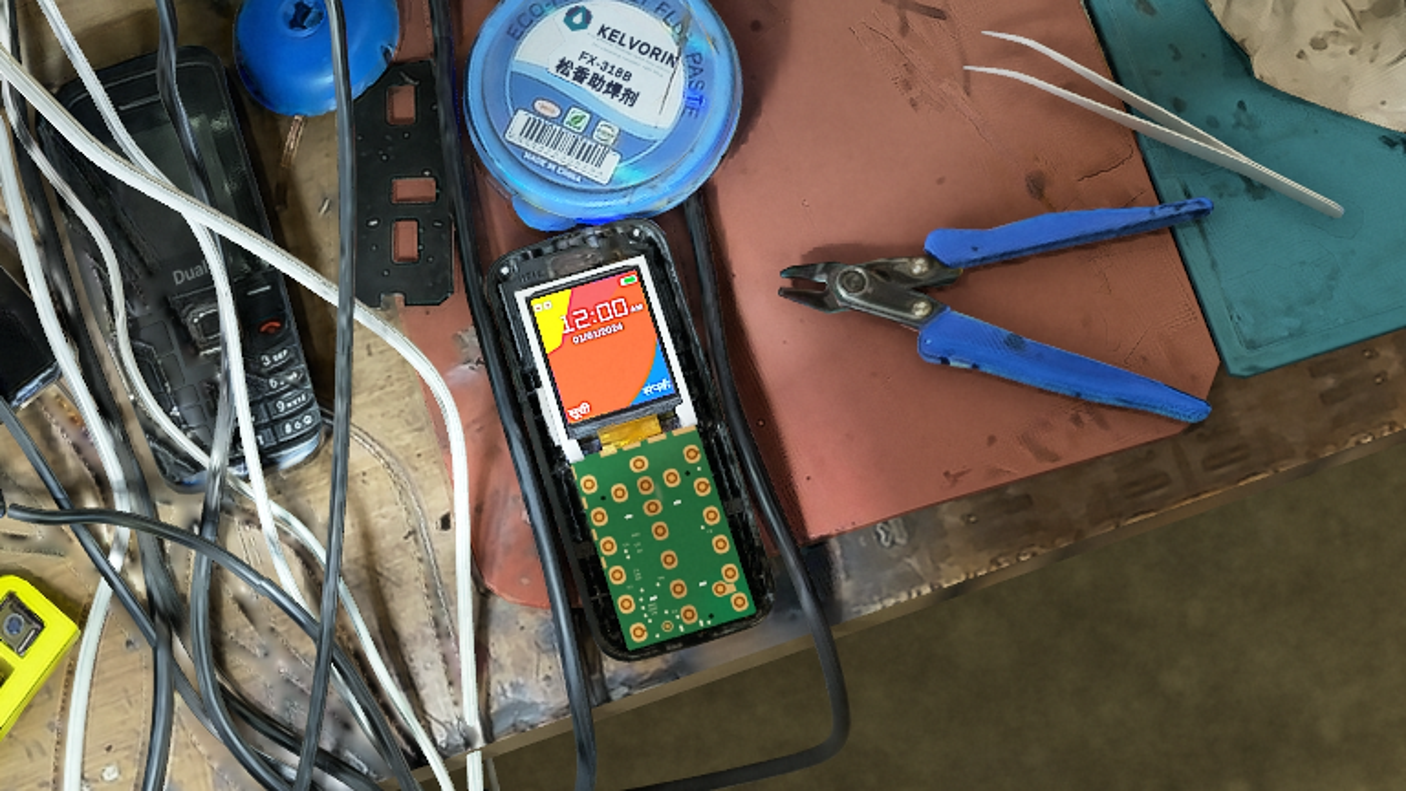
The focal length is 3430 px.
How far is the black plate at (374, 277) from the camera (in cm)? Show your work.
Real span ≈ 6.9 cm
Edge pixels: (400, 64), (405, 307)
Span in pixels = √((405 - 400)² + (307 - 64)²) = 243 px
Depth = focal length × real span / span in pixels = 3430 × 6.9 / 243 = 97.4 cm
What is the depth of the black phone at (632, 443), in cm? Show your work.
Real span ≈ 11.6 cm
Edge pixels: (566, 232), (695, 646)
Span in pixels = √((695 - 566)² + (646 - 232)²) = 434 px
Depth = focal length × real span / span in pixels = 3430 × 11.6 / 434 = 91.7 cm
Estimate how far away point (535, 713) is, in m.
0.883
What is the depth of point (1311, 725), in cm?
171.9
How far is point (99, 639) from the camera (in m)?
0.888
